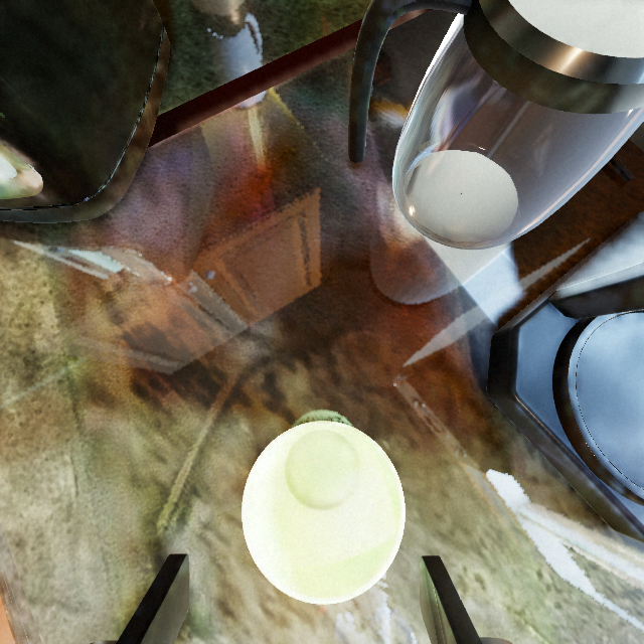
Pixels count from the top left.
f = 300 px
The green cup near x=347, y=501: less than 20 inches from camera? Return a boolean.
true
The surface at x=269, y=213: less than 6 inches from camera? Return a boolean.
false
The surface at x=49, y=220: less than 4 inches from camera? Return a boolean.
false
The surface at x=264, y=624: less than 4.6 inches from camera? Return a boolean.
false
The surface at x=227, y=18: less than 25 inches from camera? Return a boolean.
true
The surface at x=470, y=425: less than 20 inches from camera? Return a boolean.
true
